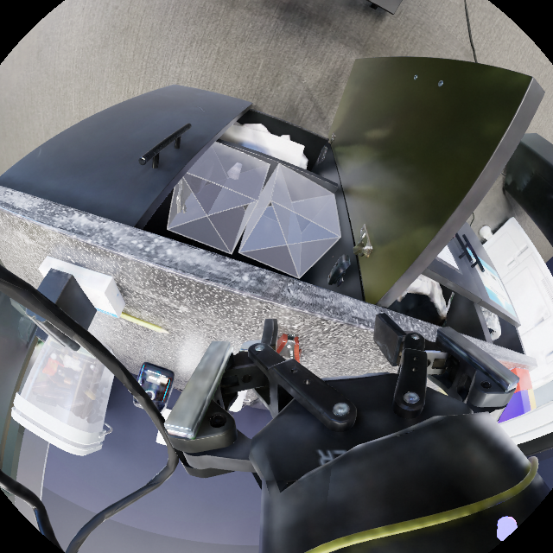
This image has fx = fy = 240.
Q1. Less than 0.08 meters between the lens and the open cabinet door near (444, 130)? True or false?
A1. false

Q2. Less than 0.2 meters between the lens and the translucent faceted container near (295, 220)? True or false?
A2. false

Q3. Less than 0.6 meters between the lens and the surface at (132, 334)? True or false?
A3. true

Q4. Less than 0.2 meters between the lens and the surface at (133, 169)? True or false?
A4. false

Q5. Less than 0.8 meters between the lens and the surface at (172, 379)? True or false?
A5. true

Q6. Less than 0.4 meters between the lens and the surface at (278, 150)? True or false?
A6. false

Q7. Of the two, the surface at (472, 194) and the surface at (356, 179), which one is farther back?
A7. surface at (356, 179)

Q8. Estimate how far from the lens the surface at (111, 410) is. Give it in metres.
A8. 0.518

